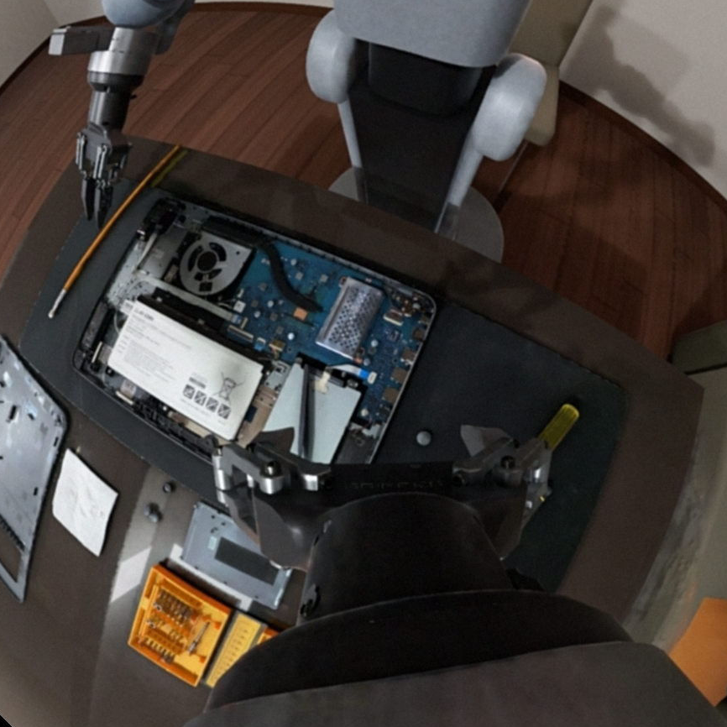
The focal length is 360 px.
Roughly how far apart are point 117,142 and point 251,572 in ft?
1.619

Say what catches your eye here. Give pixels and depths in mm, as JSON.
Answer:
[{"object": "long yellow handled screwdriver", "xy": [570, 414], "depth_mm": 335}, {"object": "grey laptop bottom cover", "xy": [23, 428], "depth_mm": 348}, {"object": "orange handled brush", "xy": [125, 203], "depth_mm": 387}, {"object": "white paper towel", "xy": [80, 495], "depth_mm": 335}]

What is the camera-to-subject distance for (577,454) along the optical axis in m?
0.348

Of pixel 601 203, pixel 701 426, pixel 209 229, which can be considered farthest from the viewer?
pixel 601 203

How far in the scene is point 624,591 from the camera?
0.323m

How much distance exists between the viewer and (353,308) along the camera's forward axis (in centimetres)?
35.6

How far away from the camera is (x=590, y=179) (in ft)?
4.157

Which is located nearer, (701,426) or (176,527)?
(176,527)

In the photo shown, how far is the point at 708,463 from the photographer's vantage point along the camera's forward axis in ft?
2.268

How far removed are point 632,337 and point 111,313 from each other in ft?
5.201

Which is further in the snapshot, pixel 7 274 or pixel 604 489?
pixel 7 274

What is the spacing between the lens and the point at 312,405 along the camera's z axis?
33.9 cm

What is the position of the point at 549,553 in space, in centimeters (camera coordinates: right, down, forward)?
(20.7, 21.7, 33.1)

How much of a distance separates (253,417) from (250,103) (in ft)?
5.384

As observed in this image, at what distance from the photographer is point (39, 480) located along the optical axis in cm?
33.8

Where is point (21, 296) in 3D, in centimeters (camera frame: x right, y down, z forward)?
(-54.1, -9.6, 38.0)

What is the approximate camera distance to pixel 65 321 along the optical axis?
0.369 m

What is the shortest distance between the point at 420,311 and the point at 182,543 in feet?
1.198
